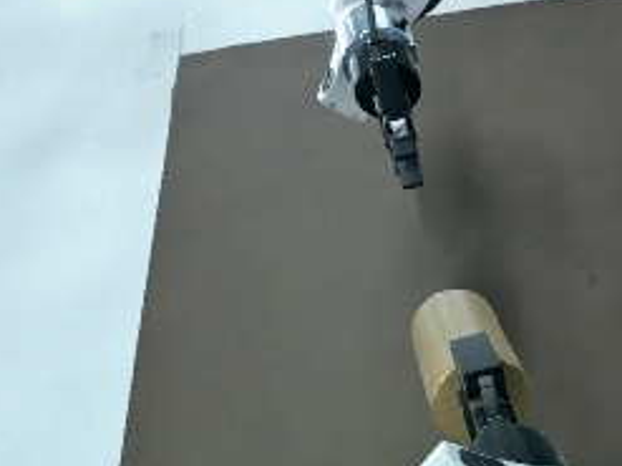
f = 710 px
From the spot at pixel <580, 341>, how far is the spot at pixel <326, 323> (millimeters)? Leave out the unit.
325

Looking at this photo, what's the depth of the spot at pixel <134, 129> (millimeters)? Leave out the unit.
1255

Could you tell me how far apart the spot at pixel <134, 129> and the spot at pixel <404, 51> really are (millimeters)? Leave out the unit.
591

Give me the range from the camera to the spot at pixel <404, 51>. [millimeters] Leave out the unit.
801

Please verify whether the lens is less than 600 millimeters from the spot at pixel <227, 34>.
nope

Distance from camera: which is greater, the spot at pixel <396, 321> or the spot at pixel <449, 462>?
spot at pixel <396, 321>

